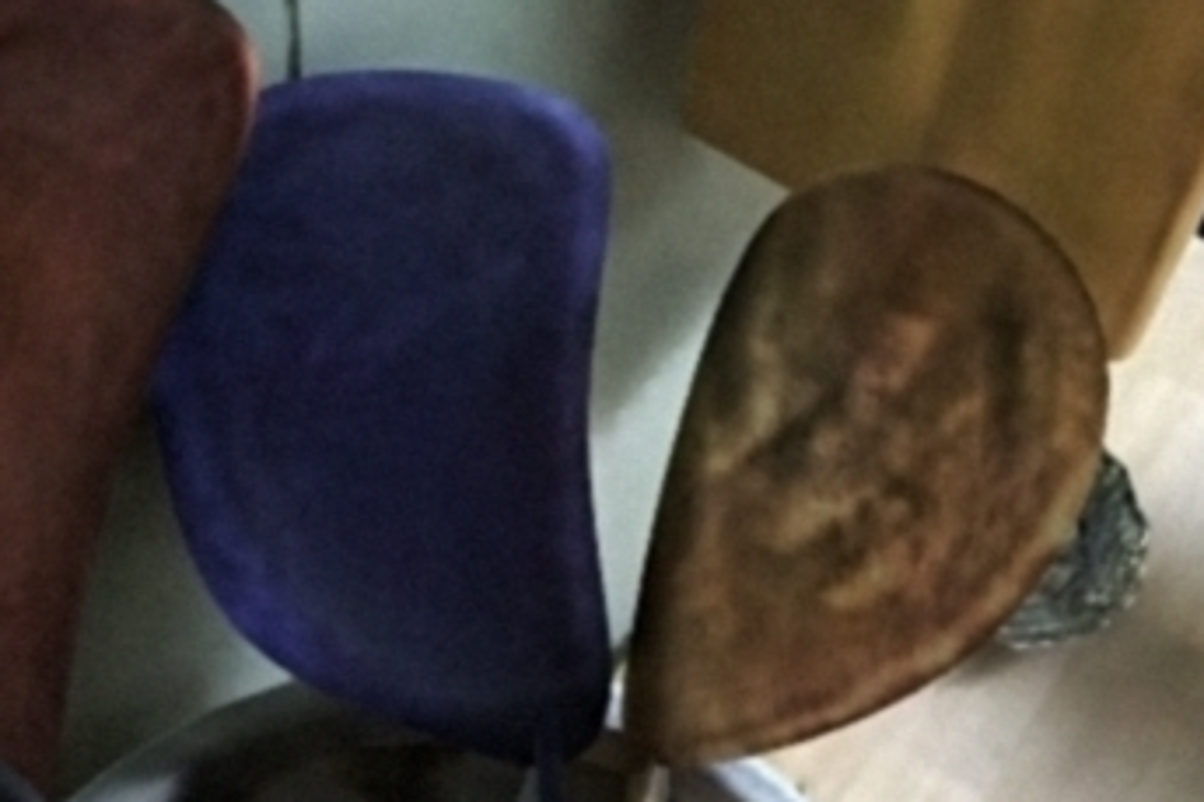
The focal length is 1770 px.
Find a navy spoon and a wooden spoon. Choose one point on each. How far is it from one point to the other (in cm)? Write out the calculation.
Navy spoon: pixel (411, 422), depth ≈ 23.6 cm
Wooden spoon: pixel (806, 422), depth ≈ 24.2 cm
Gap across the image ≈ 5.3 cm
Depth gap = 24.2 − 23.6 = 0.6 cm
Total distance = √(gap across the image² + depth gap²) = √(5.3² + 0.6²) = 5.3 cm
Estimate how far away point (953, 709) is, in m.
0.500
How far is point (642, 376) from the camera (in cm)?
40.1
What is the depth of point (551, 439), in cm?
24.2
